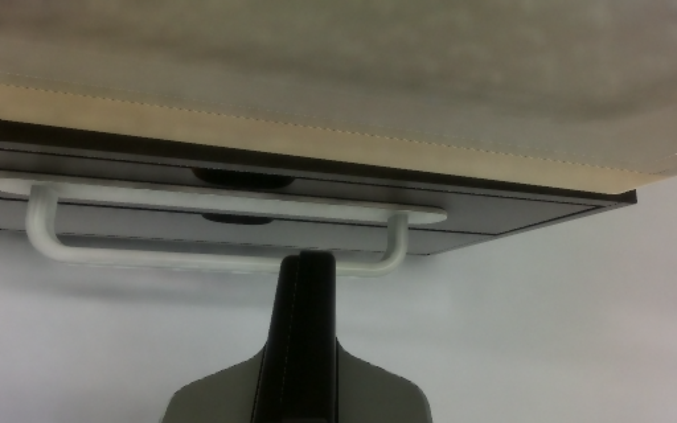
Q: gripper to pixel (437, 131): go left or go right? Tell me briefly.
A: Easy: right.
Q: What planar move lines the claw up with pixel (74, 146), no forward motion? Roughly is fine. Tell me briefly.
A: It needs 8 cm to the left and 0 cm up.
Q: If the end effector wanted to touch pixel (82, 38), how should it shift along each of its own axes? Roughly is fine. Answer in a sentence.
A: Move 5 cm to the left, 4 cm up and 3 cm forward.
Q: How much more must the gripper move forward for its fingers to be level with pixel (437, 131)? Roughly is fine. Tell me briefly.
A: That'd be 6 cm.
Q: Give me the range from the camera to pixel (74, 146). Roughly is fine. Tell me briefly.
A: Somewhere near 15 cm.
